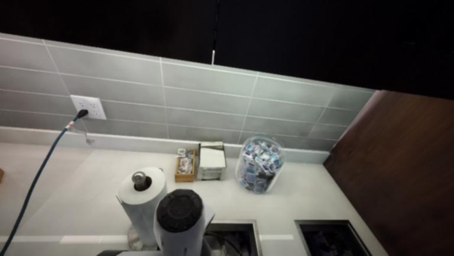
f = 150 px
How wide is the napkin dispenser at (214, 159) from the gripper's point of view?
about 124mm

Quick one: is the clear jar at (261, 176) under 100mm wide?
no

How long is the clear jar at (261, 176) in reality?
about 304mm

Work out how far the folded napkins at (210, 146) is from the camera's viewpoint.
about 810mm

